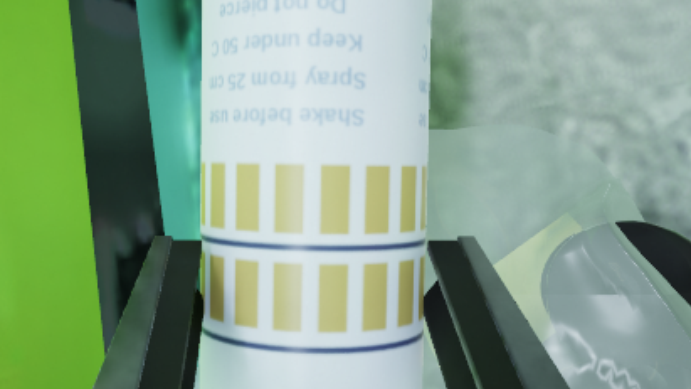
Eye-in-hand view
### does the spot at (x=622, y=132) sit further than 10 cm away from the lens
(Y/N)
Y

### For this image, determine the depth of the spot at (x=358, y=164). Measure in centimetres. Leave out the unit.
18.7

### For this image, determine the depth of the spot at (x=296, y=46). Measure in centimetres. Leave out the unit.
18.3

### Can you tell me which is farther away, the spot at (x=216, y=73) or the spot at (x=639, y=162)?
spot at (x=639, y=162)

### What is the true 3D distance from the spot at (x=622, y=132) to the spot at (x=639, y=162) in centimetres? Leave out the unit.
1.1

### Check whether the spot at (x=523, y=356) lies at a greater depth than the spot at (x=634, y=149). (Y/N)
N

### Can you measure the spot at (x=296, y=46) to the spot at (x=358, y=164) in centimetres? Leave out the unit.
3.1

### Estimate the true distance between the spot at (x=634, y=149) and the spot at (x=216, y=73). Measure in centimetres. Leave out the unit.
14.6

